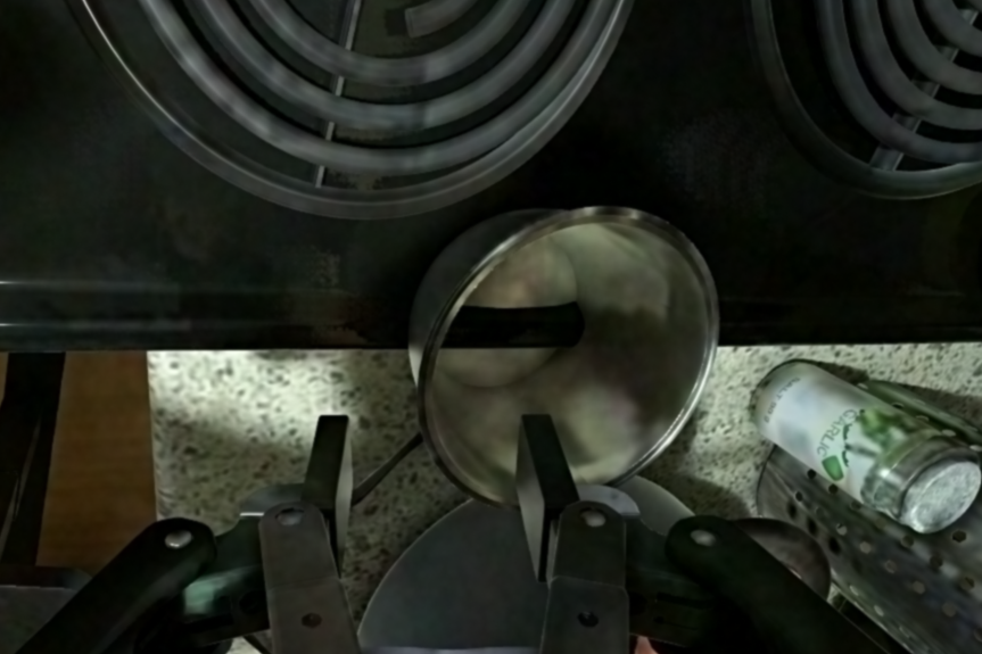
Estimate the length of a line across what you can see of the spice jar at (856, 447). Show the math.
Real size ~ 4.7 cm
Edges: (836, 485), (882, 401)
Size in the image = sqrt((882 - 836)**2 + (485 - 401)**2) = 96 px
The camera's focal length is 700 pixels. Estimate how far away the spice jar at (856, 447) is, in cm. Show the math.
Distance from the camera = focal length * real size / size in the image = 700 * 4.7 / 96 = 34.3 cm
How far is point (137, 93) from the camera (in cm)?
19.9
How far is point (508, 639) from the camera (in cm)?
28.8
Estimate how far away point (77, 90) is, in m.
0.20
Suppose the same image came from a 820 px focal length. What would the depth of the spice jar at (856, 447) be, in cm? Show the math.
Distance from the camera = focal length * real size / size in the image = 820 * 4.7 / 96 = 40.1 cm
